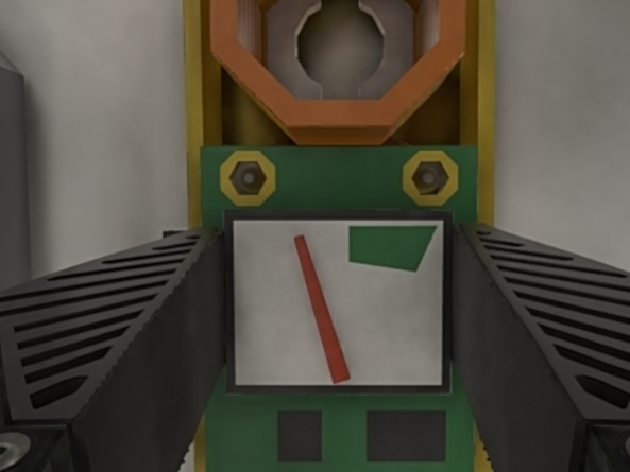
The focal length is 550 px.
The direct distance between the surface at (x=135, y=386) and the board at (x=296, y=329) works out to 0.045 metres.
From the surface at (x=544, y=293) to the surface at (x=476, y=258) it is 0.015 metres.
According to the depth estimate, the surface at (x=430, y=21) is 0.122 metres from the camera.
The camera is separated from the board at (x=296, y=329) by 0.106 metres.
